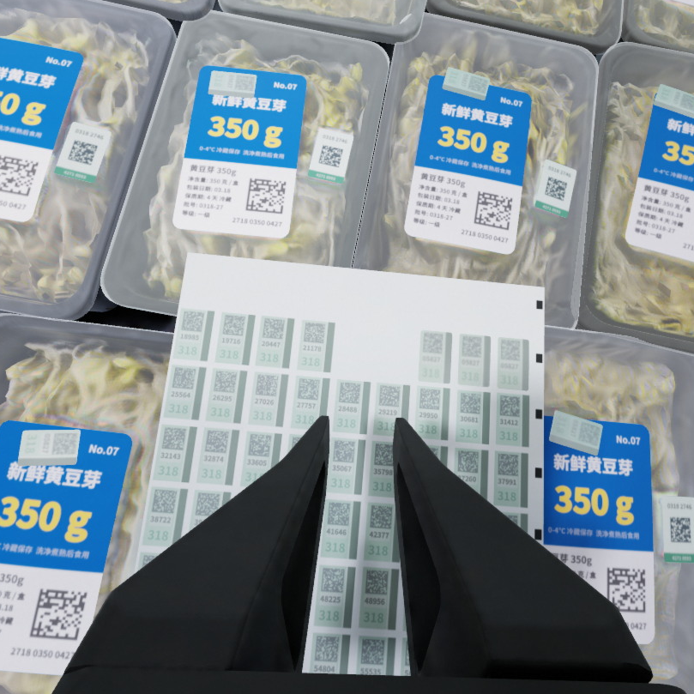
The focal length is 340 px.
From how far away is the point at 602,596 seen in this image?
0.04 meters

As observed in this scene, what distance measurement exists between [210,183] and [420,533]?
19.1cm

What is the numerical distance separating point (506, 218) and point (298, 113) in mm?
128

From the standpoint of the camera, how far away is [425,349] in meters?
0.17

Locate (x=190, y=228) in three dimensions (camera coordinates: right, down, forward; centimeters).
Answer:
(-8.0, -6.1, 18.2)

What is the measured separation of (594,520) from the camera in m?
0.15

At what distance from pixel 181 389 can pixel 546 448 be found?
17.5cm

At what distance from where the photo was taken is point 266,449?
15.6cm

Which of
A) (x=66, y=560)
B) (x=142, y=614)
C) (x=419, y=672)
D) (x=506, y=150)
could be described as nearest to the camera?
(x=142, y=614)

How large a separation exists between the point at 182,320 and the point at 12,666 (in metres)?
0.16

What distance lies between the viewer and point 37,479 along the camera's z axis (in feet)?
0.51

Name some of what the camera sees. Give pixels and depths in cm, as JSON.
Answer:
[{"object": "small green label", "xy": [441, 345], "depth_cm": 16.5}]

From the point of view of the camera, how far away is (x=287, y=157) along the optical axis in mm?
190

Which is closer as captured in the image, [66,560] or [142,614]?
[142,614]

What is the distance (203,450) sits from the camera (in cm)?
15.6

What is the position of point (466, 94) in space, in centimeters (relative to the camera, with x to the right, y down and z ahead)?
(6.8, -14.2, 19.6)

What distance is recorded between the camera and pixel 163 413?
0.16m

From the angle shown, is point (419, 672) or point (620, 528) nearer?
point (419, 672)
